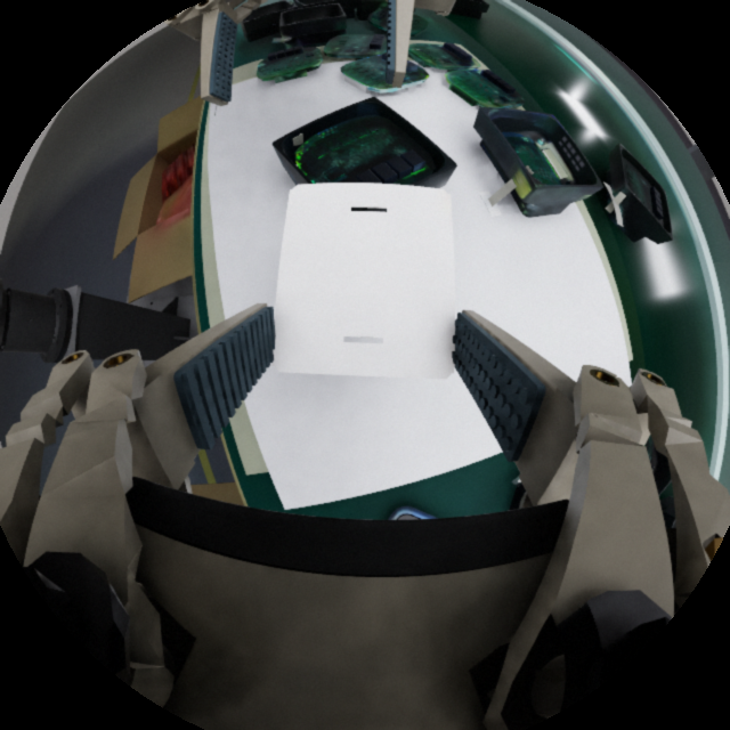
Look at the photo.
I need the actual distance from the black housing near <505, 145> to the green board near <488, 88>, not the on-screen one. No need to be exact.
0.16 m
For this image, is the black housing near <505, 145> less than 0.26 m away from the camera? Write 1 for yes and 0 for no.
1
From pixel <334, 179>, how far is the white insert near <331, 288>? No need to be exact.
0.10 m
